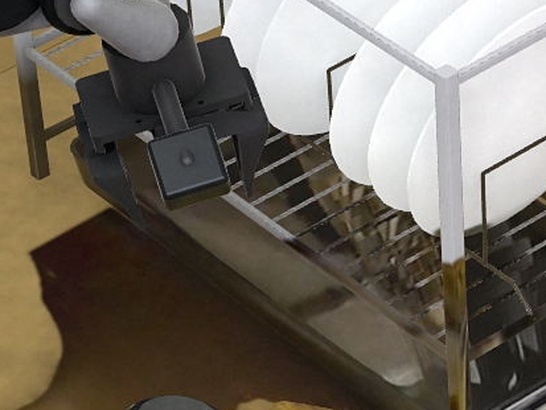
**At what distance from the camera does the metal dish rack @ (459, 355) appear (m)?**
2.42 m

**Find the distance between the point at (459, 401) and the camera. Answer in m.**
2.44 m

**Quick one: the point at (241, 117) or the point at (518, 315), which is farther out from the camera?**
the point at (518, 315)

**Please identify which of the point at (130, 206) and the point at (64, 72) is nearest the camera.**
the point at (130, 206)

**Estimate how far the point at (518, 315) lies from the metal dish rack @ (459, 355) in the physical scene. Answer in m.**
0.23 m

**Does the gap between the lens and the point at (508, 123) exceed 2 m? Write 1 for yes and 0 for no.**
1

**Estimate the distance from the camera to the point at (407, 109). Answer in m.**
2.43 m

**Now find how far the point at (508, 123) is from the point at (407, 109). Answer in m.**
0.07 m

